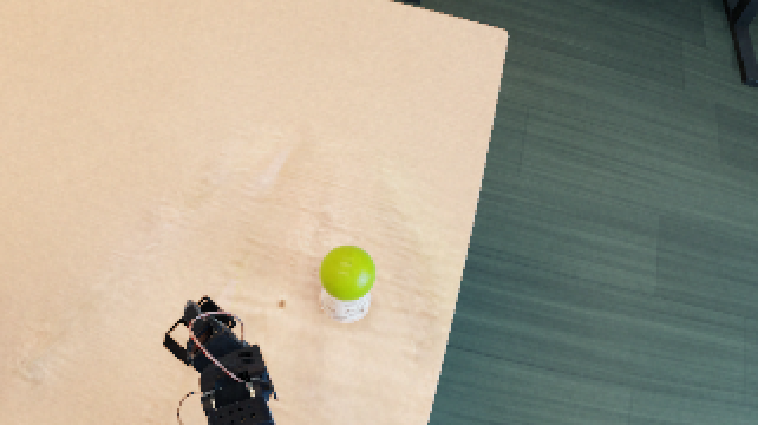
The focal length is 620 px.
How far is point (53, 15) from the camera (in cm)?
94.8
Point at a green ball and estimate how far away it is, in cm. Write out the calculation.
Location: (350, 277)
Edge pixels: (319, 273), (375, 273)
Apparent span = 375 - 319 = 56 px
Real span ≈ 5.9 cm
Distance = focal length × real span / apparent span = 620 × 5.9 / 56 = 65.3 cm
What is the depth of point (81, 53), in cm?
90.6
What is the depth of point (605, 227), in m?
1.644
